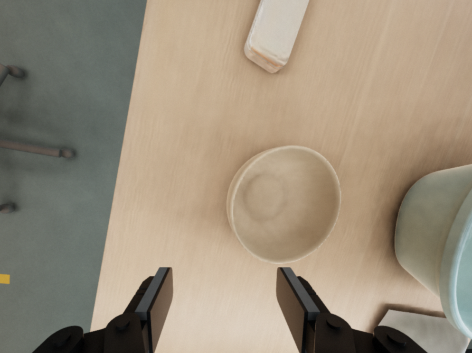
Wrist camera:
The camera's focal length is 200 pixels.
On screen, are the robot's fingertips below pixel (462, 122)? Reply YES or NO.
YES.
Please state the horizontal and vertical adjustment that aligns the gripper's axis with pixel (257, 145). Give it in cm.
right 3.6, up 8.7
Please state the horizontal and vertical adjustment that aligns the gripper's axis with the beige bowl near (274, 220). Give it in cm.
right 5.6, up 0.9
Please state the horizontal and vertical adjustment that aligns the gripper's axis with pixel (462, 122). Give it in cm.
right 31.3, up 12.0
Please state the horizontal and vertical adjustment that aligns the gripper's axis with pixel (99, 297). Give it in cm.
left 12.1, down 6.2
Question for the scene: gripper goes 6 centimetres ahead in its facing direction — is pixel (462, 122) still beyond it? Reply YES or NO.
YES.
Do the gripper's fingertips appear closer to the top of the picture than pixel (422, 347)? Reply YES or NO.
YES.
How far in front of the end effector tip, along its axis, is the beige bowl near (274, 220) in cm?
9.2
